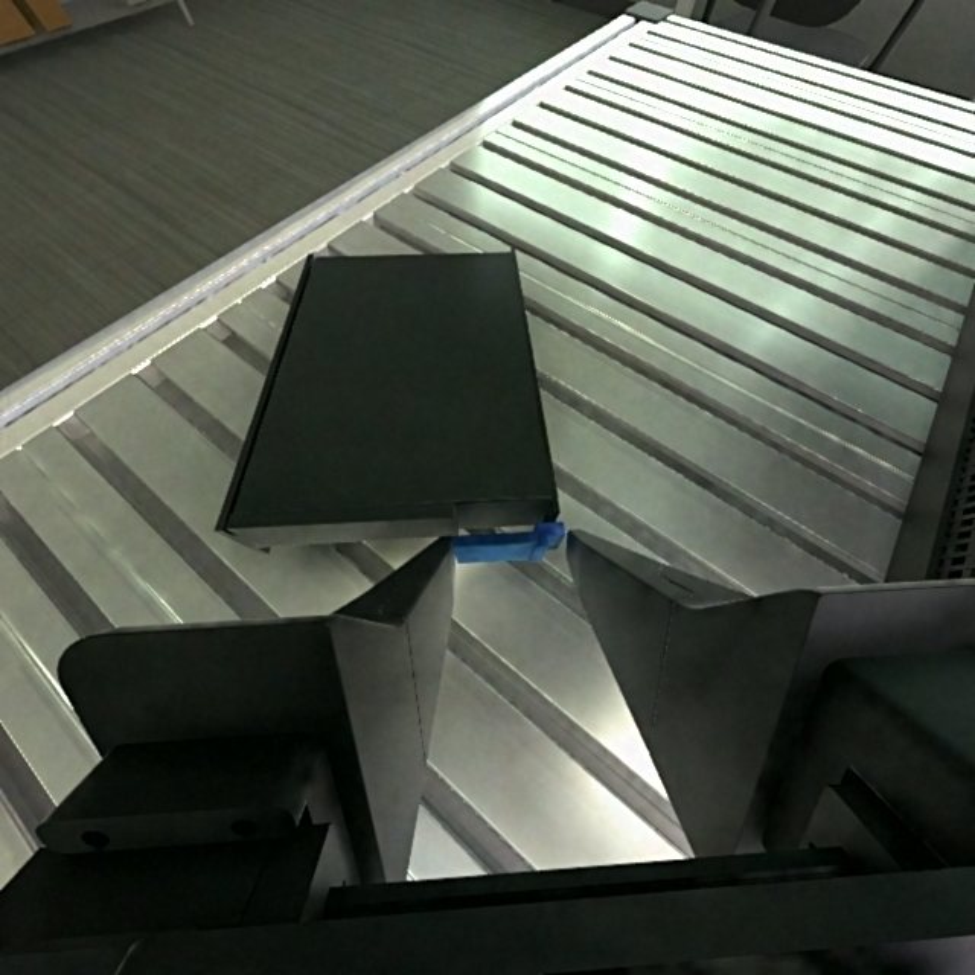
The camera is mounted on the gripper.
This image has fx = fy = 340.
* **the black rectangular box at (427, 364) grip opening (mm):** 106
